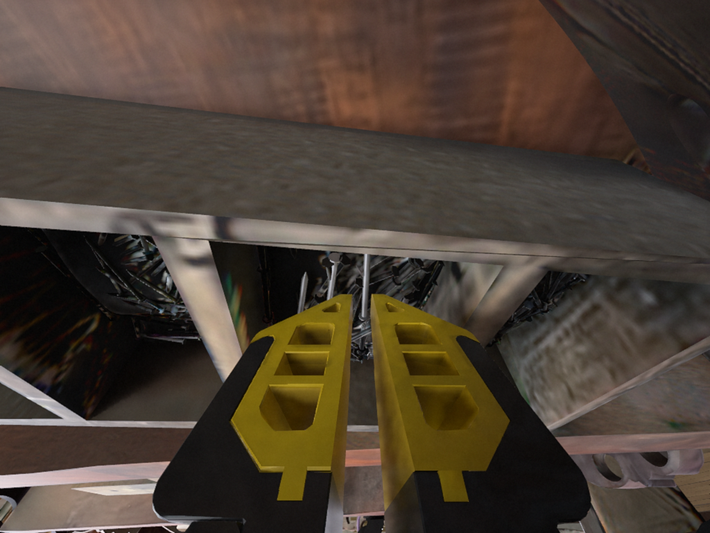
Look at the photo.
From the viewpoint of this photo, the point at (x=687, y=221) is 88 mm away.
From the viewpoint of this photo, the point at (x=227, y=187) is 69 mm away.
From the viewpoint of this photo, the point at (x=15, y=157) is 67 mm away.
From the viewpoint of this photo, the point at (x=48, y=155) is 70 mm away.
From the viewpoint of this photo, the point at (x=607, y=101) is 126 mm away.
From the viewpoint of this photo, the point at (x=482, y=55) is 113 mm away.
